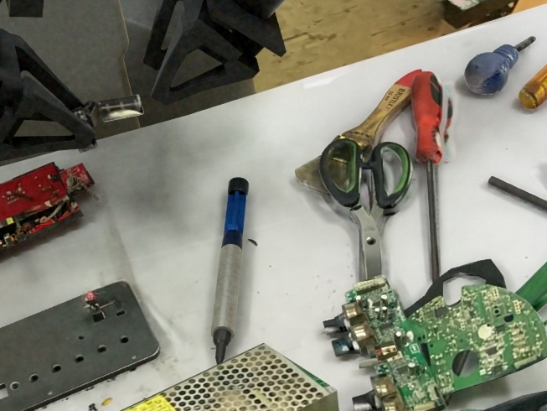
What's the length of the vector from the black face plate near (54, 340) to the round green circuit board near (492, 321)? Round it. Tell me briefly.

Just about 13 inches.

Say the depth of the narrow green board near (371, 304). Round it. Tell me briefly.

Looks like 37 inches.

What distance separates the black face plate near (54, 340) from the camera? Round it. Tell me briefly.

Maybe 38 inches.

